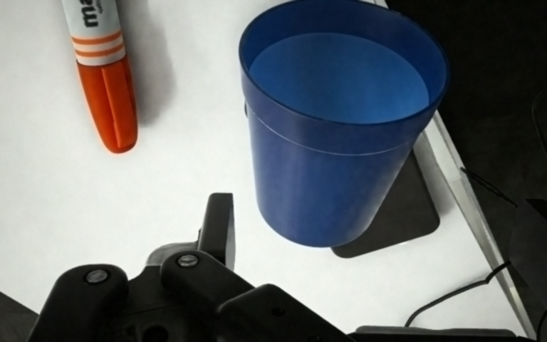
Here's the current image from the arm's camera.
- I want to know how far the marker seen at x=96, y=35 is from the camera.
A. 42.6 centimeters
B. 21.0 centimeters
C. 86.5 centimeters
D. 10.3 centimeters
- B. 21.0 centimeters
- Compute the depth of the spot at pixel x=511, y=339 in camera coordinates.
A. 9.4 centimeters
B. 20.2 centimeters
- A. 9.4 centimeters
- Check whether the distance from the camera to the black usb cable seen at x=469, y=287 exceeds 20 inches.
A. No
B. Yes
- A. No
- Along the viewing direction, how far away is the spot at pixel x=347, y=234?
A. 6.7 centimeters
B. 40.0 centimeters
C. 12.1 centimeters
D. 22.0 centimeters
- D. 22.0 centimeters
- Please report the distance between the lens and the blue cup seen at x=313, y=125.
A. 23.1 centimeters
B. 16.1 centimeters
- B. 16.1 centimeters
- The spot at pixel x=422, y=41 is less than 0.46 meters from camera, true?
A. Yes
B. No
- A. Yes
